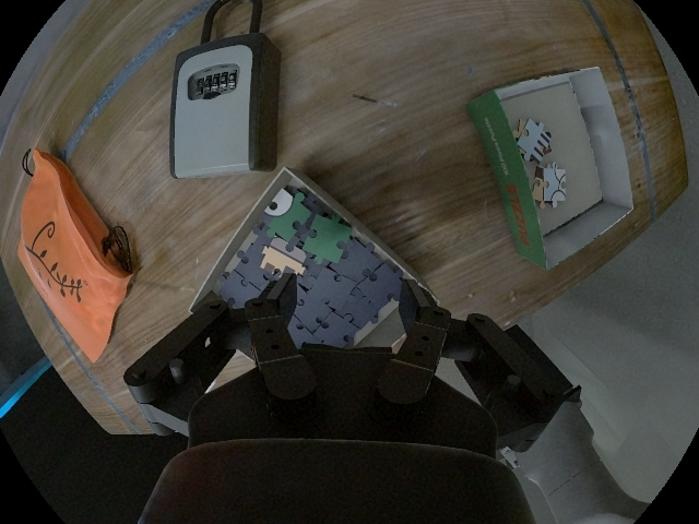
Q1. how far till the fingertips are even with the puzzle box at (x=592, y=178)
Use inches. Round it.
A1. 3 in.

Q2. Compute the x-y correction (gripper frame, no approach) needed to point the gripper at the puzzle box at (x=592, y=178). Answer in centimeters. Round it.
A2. 27 cm to the right, 9 cm up.

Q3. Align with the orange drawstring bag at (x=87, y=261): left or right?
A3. Left.

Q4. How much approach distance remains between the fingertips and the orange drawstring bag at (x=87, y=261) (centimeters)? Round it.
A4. 4 cm.

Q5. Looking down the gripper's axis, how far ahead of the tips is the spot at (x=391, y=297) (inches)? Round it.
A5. 3 in.

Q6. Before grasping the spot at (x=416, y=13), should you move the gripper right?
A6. Yes.

